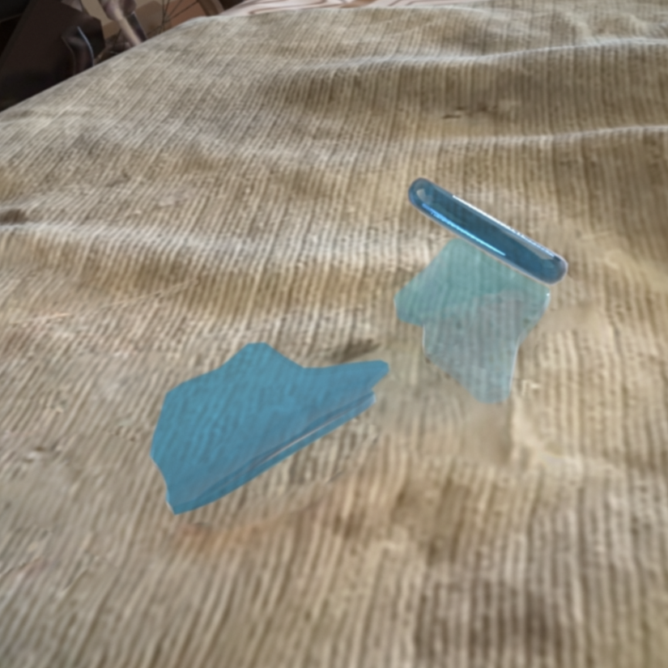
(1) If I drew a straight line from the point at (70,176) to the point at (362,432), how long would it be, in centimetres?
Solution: I get 15.6 centimetres.
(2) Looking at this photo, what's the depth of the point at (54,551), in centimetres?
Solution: 16.8 centimetres from the camera.
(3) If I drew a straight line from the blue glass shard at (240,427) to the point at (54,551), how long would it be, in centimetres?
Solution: I get 3.9 centimetres.
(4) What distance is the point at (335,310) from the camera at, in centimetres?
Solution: I'd say 21.9 centimetres.
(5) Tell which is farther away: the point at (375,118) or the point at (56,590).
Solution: That's the point at (375,118).
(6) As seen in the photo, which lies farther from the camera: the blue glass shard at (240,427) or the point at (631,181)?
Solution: Farther: the point at (631,181)
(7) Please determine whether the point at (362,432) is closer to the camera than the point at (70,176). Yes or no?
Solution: yes
